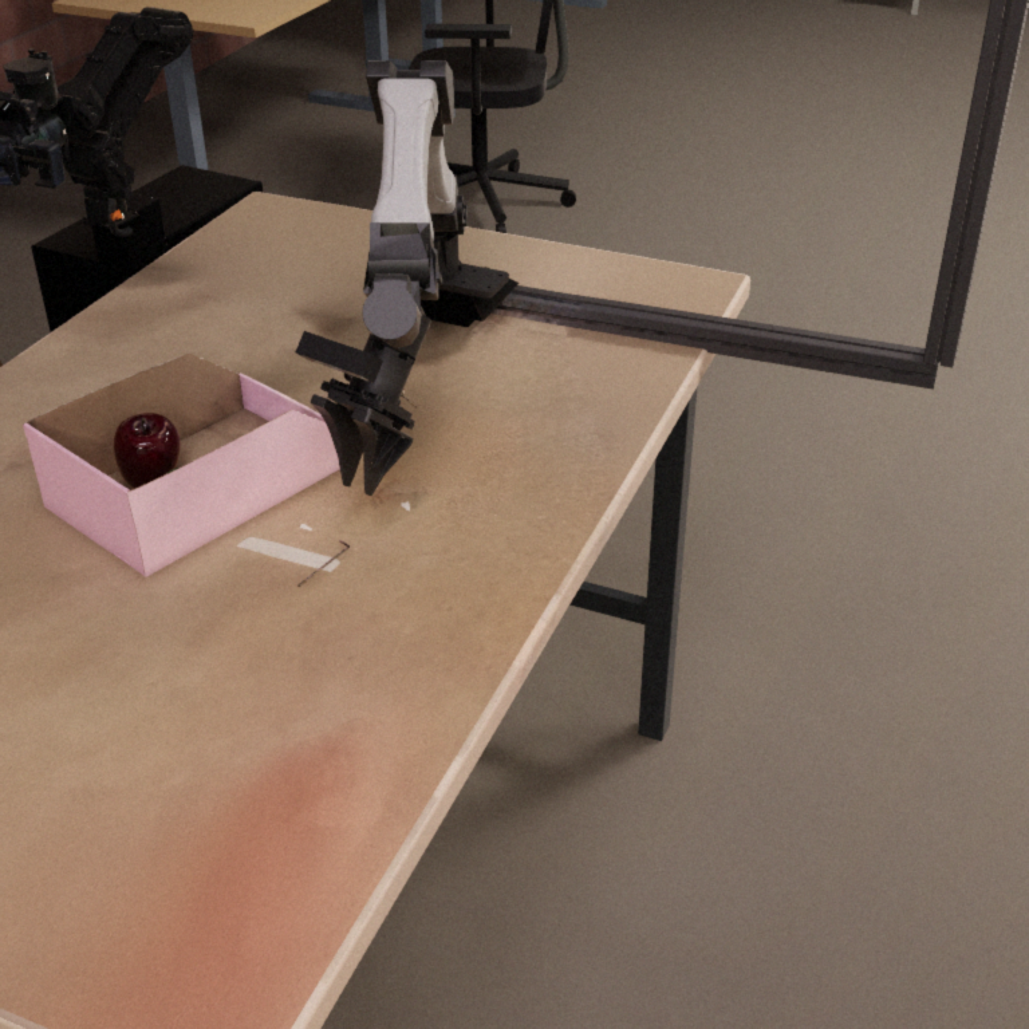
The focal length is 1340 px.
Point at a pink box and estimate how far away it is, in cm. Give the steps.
Location: (272, 436)
Opposite edges: (56, 514), (289, 398)
Size in pixels = sqrt((289 - 56)^2 + (514 - 398)^2) = 260 px
True size: about 32.3 cm
Depth = focal length * true size / size in pixels = 1340 * 32.3 / 260 = 166.5 cm
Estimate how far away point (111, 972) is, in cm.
108.0
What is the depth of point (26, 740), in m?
1.293
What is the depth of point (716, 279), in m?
2.099
